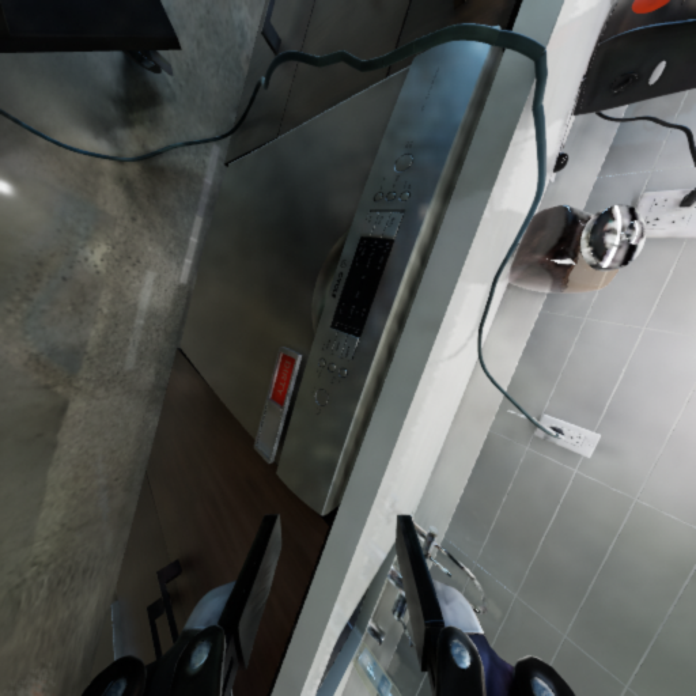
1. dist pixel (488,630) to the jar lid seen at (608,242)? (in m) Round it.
approximately 1.08 meters
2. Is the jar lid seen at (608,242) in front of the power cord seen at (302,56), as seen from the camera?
no
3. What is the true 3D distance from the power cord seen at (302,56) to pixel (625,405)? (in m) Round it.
approximately 0.96 meters
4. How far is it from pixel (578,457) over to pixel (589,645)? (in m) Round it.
approximately 0.44 meters
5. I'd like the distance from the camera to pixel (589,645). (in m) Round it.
approximately 0.51 meters
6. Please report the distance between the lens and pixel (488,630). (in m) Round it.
approximately 0.62 meters
